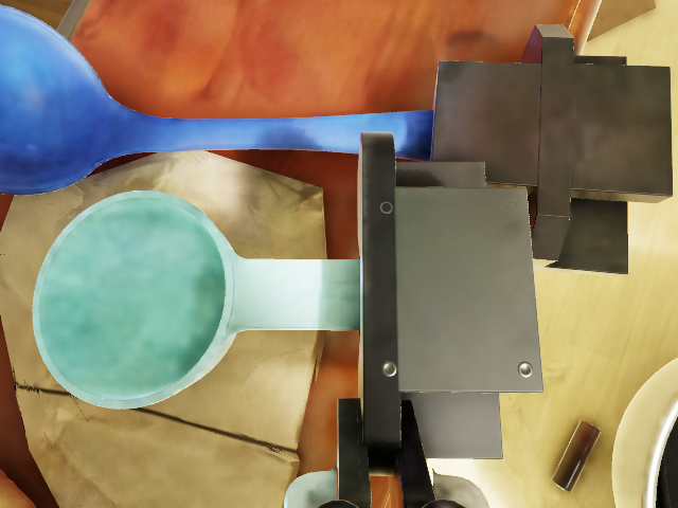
Question: Length of the straight line joining the turquoise scoop at (x=135, y=291) and the surface at (x=500, y=329) in millimeters?
Answer: 138 mm

Question: How far is the surface at (x=462, y=478) to the battery at (x=585, y=446) in millimeters?
Answer: 271 mm

Question: How far is the surface at (x=462, y=478) from me, looking through this camera in millimeters?
Answer: 104 mm

